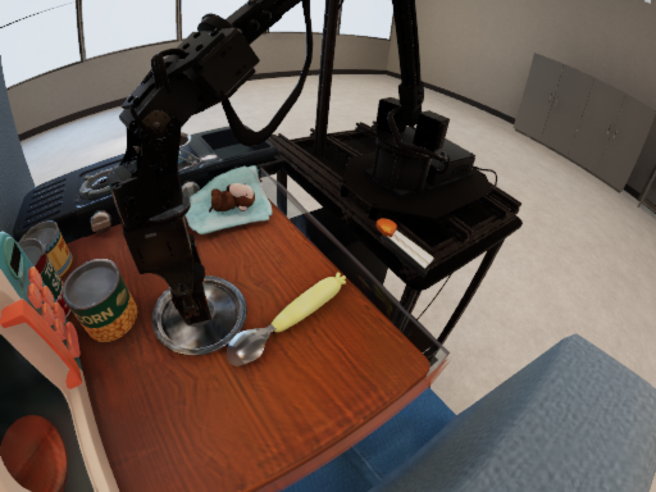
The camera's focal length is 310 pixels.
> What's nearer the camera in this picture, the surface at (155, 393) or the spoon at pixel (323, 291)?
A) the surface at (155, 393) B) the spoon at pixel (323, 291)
A) the surface at (155, 393)
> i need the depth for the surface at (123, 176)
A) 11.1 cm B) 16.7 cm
B) 16.7 cm
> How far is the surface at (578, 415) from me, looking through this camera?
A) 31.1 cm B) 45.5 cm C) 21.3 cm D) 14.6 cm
D) 14.6 cm
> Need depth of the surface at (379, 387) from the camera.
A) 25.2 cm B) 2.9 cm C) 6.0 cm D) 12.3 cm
A) 25.2 cm
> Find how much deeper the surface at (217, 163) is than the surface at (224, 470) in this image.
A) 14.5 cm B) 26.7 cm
B) 26.7 cm
